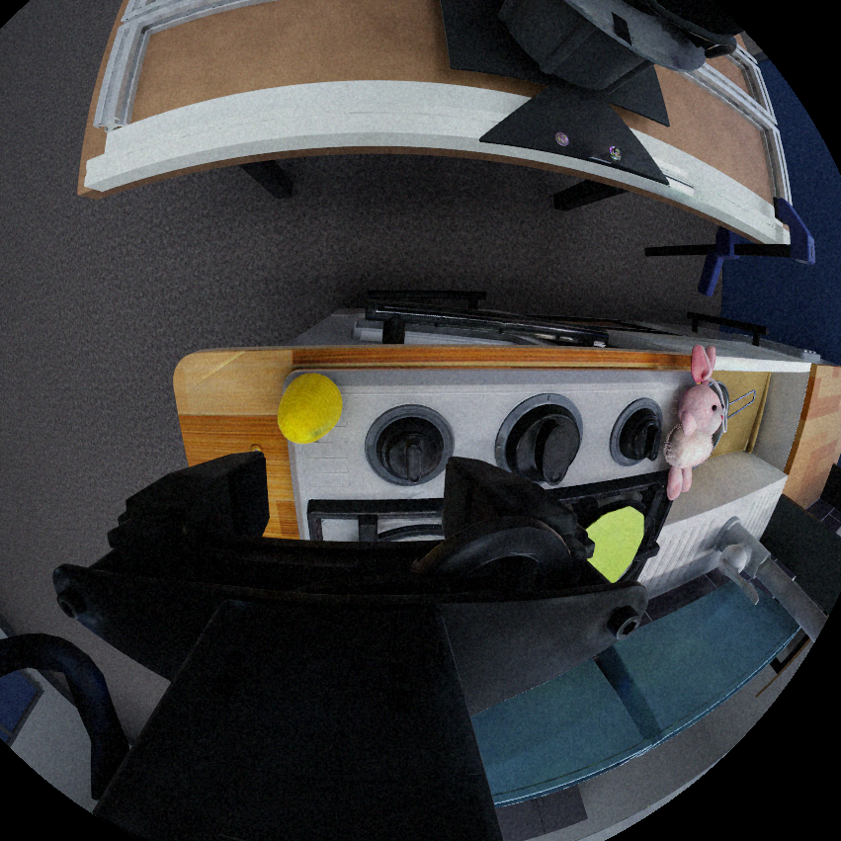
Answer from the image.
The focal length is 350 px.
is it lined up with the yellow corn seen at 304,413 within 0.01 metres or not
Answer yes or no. No.
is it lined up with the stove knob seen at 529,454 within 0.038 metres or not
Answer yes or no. No.
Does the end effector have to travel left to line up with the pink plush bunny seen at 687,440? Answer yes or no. No.
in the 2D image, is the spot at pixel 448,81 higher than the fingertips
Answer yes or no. Yes.
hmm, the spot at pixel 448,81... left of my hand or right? Right.
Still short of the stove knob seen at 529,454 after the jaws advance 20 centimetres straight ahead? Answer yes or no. No.
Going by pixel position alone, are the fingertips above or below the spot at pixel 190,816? Above.
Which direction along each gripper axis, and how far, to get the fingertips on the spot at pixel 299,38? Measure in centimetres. Left: 3.9 centimetres; up: 24.6 centimetres; forward: 4.9 centimetres.
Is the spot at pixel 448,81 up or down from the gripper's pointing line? Up.
